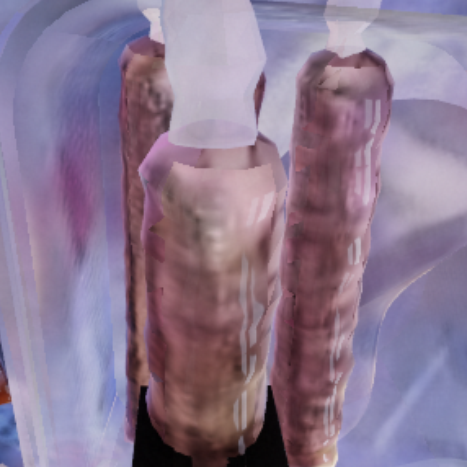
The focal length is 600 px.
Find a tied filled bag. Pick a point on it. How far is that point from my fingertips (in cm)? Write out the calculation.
Where the fingertips would meet: at (204, 439), depth: about 12.0 cm
Tied filled bag: at (193, 253), depth: about 8.1 cm
Ahead = object depth - fingertip depth = 8.1 - 12.0 = -3.9 cm
Right of the fingertips: about -0.3 cm
Down from the fingertips: about -4.0 cm
Distance = sqrt(ahead^2 + right^2 + down^2) = sqrt((-3.9)^2 + (-0.3)^2 + (-4.0)^2) = 5.6 cm
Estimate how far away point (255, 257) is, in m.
0.082
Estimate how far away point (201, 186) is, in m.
0.077
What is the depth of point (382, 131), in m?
0.128
